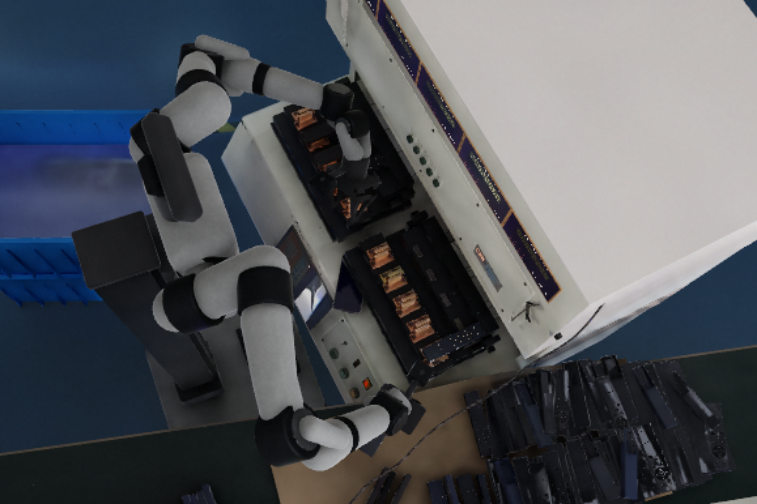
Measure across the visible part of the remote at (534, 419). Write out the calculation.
Real size ≈ 15.5 cm
Opposite edges: (519, 382), (546, 446)
Apparent size = sqrt((546 - 519)^2 + (446 - 382)^2) = 69 px
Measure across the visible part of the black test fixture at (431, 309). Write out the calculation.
Real size ≈ 37.2 cm
Opposite edges: (391, 234), (460, 362)
Apparent size = sqrt((460 - 391)^2 + (362 - 234)^2) = 145 px
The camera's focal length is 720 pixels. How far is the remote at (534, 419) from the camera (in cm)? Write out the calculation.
Depth = focal length * real size / apparent size = 720 * 15.5 / 69 = 161.7 cm
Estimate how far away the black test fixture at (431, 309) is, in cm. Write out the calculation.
Depth = focal length * real size / apparent size = 720 * 37.2 / 145 = 184.7 cm
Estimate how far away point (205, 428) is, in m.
1.668
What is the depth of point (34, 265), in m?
2.145
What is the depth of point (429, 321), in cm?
172.8
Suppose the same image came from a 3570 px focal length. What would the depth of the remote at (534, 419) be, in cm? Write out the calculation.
Depth = focal length * real size / apparent size = 3570 * 15.5 / 69 = 802.0 cm
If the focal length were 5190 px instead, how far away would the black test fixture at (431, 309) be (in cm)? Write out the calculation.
Depth = focal length * real size / apparent size = 5190 * 37.2 / 145 = 1331.5 cm
